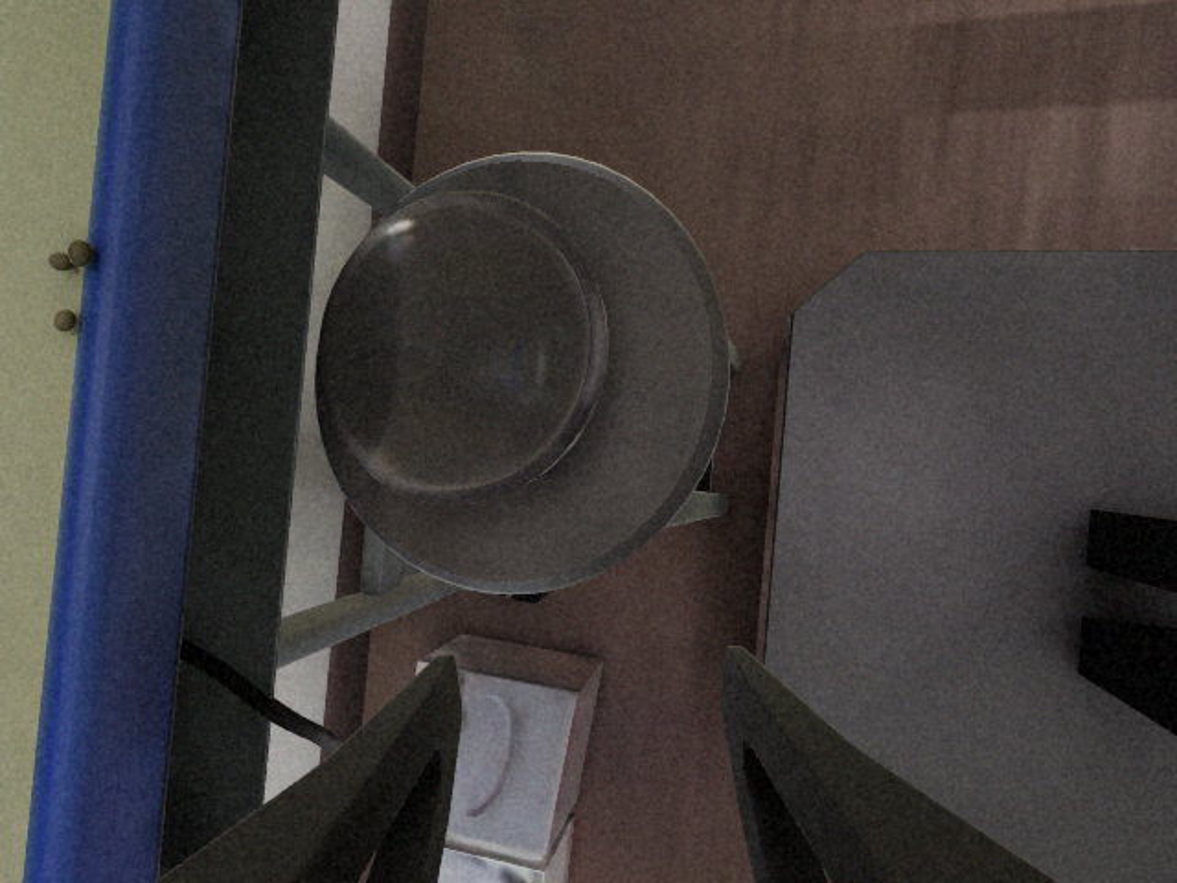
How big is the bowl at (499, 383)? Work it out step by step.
Actual size ≈ 14.0 cm
Opposite edges: (463, 191), (463, 503)
Size in pixels = 503 - 191 = 312 px
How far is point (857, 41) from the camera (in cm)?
82.8
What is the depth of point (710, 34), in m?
0.882
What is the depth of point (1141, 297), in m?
0.520
